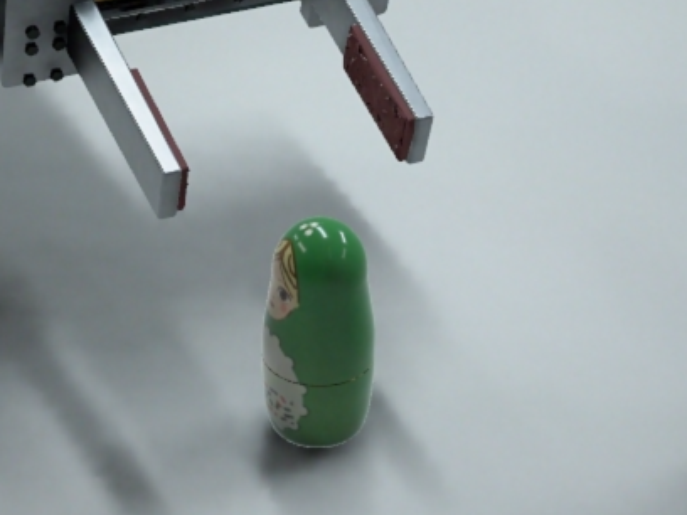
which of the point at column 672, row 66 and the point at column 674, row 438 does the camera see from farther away The point at column 672, row 66.
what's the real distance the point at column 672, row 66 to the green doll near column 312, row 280 About 0.257 meters.
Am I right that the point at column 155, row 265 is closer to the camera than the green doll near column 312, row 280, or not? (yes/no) No.
